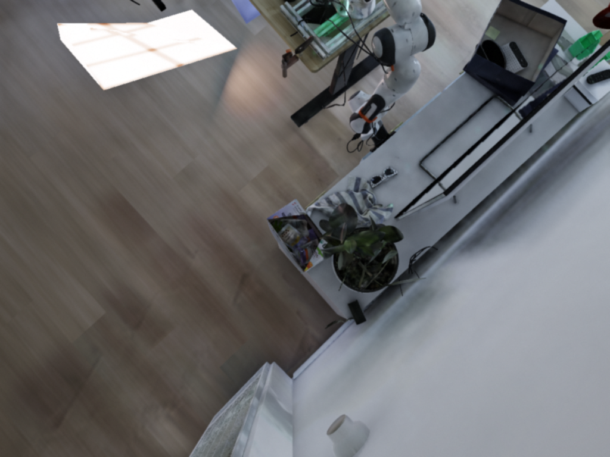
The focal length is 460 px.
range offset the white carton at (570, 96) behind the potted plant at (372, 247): 1.5 ft
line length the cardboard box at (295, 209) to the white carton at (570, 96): 4.2 ft
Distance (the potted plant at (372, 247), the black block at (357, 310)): 1.3 ft
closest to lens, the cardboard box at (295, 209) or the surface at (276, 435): the surface at (276, 435)
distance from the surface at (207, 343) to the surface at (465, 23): 7.6 ft
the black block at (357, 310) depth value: 5.9 ft
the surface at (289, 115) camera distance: 8.4 ft
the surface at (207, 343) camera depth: 7.8 ft
